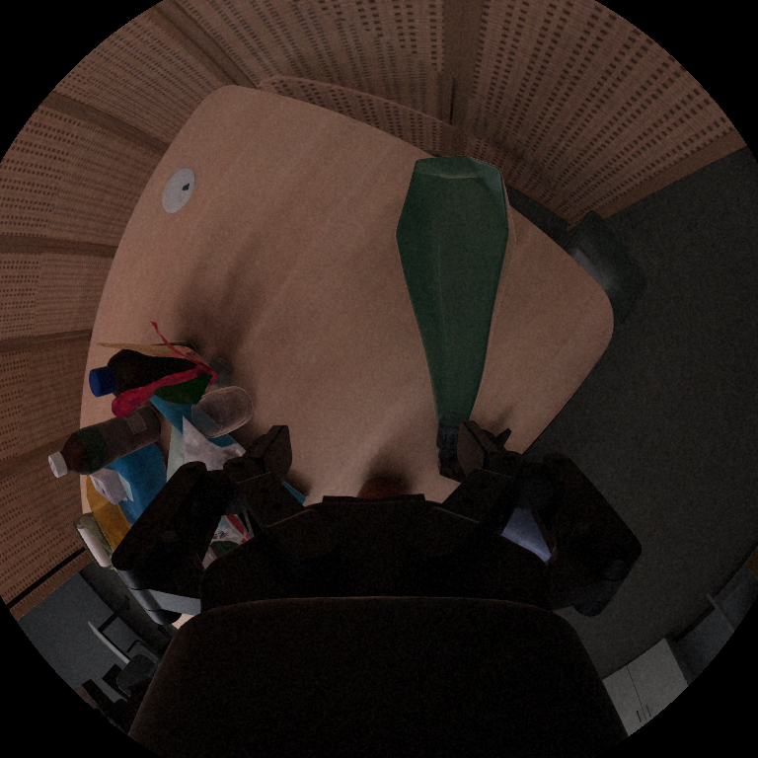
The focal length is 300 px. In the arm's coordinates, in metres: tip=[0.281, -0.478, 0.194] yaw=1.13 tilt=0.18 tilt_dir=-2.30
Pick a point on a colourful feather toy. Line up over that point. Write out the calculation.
Colourful feather toy: at (210, 373)
Where the gripper would land: (402, 375)
Gap right in the image ≈ -0.228 m
Gap up in the image ≈ 0.007 m
Image right, in the arm's axes = (cos(yaw), sin(yaw)) = (cos(1.13), sin(1.13)) = (0.427, 0.904)
Image up, in the arm's axes = (-sin(yaw), cos(yaw)) = (-0.904, 0.427)
Move = gap right × image right + gap up × image up = -0.228 × (0.427, 0.904) + 0.007 × (-0.904, 0.427) = (-0.104, -0.203) m
Goal = tip + move = (0.281, -0.478) + (-0.104, -0.203) = (0.177, -0.681) m
Length of the move = √((-0.104)² + (-0.203)²) = 0.228 m
Lined up already (within 0.02 m)? 0.228 ≥ 0.02, so no
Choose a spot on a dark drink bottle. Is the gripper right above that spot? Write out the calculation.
Dark drink bottle: at (77, 450)
Where the gripper would land: (402, 375)
Gap right in the image ≈ -0.392 m
Gap up in the image ≈ -0.068 m
Image right, in the arm's axes = (cos(yaw), sin(yaw)) = (cos(1.13), sin(1.13)) = (0.427, 0.904)
Image up, in the arm's axes = (-sin(yaw), cos(yaw)) = (-0.904, 0.427)
Move = gap right × image right + gap up × image up = -0.392 × (0.427, 0.904) + (-0.068) × (-0.904, 0.427) = (-0.106, -0.383) m
Goal = tip + move = (0.281, -0.478) + (-0.106, -0.383) = (0.175, -0.861) m
Length of the move = √((-0.106)² + (-0.383)²) = 0.397 m
Lined up (within 0.02 m)? 0.397 ≥ 0.02, so no
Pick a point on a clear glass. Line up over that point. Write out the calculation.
Clear glass: at (213, 418)
Where the gripper would land: (402, 375)
Gap right in the image ≈ -0.231 m
Gap up in the image ≈ -0.049 m
Image right, in the arm's axes = (cos(yaw), sin(yaw)) = (cos(1.13), sin(1.13)) = (0.427, 0.904)
Image up, in the arm's axes = (-sin(yaw), cos(yaw)) = (-0.904, 0.427)
Move = gap right × image right + gap up × image up = -0.231 × (0.427, 0.904) + (-0.049) × (-0.904, 0.427) = (-0.054, -0.230) m
Goal = tip + move = (0.281, -0.478) + (-0.054, -0.230) = (0.227, -0.708) m
Length of the move = √((-0.054)² + (-0.230)²) = 0.236 m
Lined up already (within 0.02 m)? 0.236 ≥ 0.02, so no
